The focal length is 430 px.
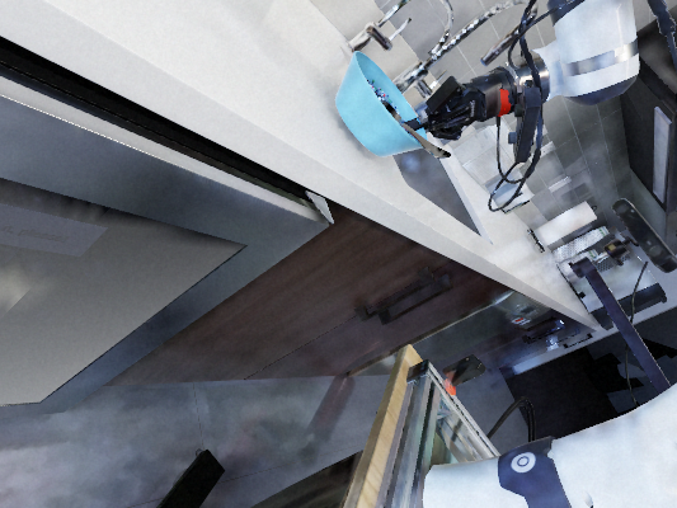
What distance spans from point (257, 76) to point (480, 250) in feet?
2.298

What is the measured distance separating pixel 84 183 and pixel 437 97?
0.520m

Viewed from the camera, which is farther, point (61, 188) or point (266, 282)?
point (266, 282)

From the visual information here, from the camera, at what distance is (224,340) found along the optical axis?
3.166 ft

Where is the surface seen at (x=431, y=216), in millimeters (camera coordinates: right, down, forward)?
(175, -71, 810)

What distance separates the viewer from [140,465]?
3.398ft

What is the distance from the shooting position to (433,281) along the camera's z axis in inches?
37.22

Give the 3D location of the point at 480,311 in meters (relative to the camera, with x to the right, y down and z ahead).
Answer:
(0.486, 0.196, 1.466)

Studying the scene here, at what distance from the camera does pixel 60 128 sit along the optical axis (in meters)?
0.324

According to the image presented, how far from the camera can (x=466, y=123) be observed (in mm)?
740

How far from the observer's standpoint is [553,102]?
62.83 inches

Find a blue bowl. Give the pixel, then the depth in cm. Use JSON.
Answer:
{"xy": [385, 137], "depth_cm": 62.0}

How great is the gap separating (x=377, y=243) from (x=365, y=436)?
1237 mm

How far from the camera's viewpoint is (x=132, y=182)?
0.393 m

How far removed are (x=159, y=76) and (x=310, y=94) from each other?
0.295 metres

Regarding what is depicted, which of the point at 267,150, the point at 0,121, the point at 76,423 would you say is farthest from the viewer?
the point at 76,423

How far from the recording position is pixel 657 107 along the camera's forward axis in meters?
1.371

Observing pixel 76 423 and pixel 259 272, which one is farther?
pixel 76 423
